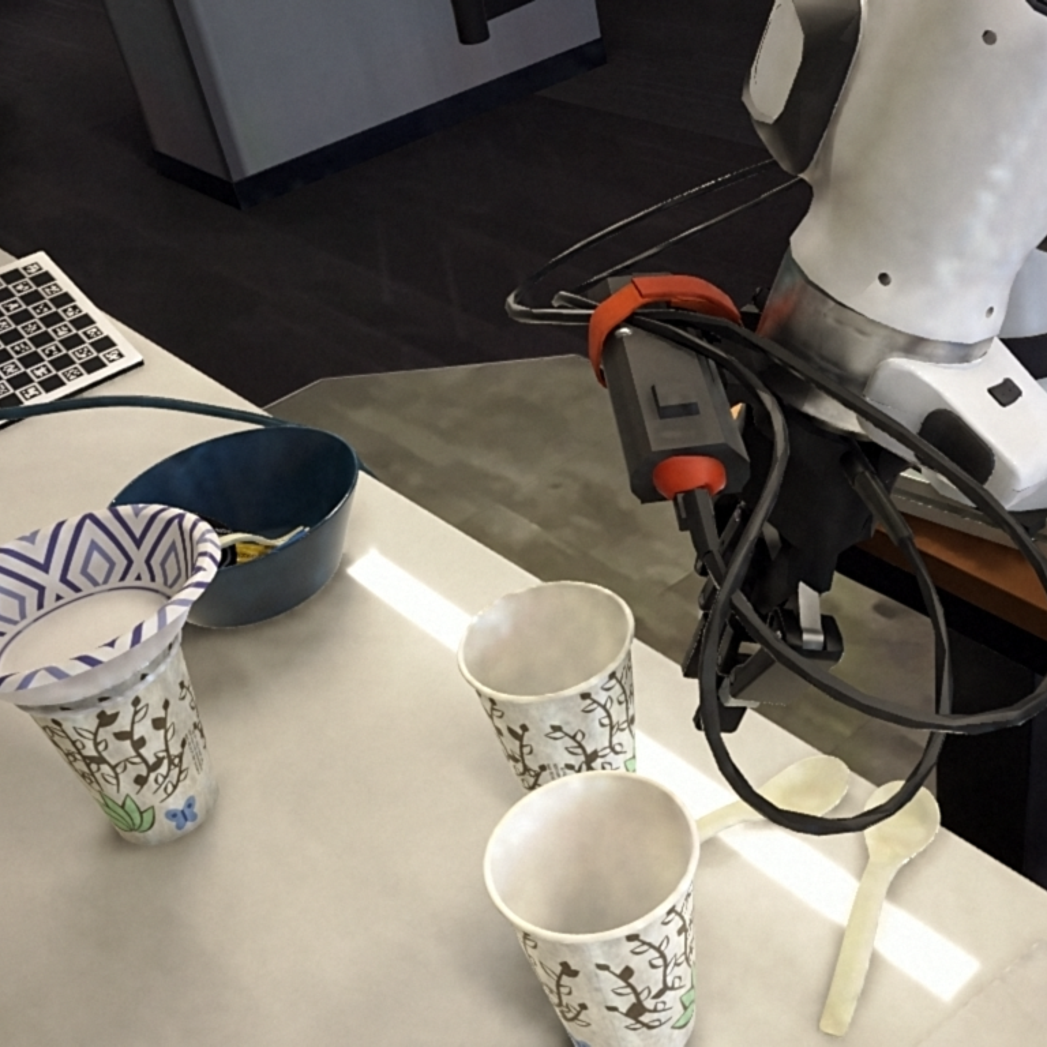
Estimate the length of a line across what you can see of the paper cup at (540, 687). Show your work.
Actual span: about 7.6 cm
Endpoints: (480, 700), (632, 668)
Apparent span = sqrt((632 - 480)^2 + (700 - 668)^2) = 155 px
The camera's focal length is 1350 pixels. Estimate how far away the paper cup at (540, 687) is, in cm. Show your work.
Depth = focal length * actual span / apparent span = 1350 * 7.6 / 155 = 66.2 cm
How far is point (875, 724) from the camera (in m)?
1.947
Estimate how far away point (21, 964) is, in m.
0.690
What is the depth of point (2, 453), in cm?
114.4
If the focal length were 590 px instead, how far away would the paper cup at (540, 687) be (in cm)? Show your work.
Depth = focal length * actual span / apparent span = 590 * 7.6 / 155 = 28.9 cm
